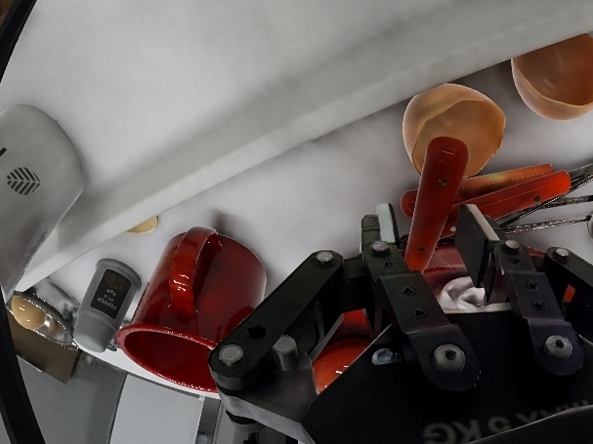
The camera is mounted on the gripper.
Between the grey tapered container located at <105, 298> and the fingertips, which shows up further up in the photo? The fingertips are further up in the photo.
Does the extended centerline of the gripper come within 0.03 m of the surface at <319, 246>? No.
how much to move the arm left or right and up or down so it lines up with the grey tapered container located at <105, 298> Move 0.221 m left and 0.087 m down to align with the grey tapered container located at <105, 298>.
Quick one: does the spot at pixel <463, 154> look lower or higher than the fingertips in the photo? The spot at pixel <463, 154> is higher in the photo.
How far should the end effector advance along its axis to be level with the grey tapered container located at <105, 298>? The grey tapered container located at <105, 298>: 0.033 m.
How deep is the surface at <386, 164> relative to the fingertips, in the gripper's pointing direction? 0.038 m or so.
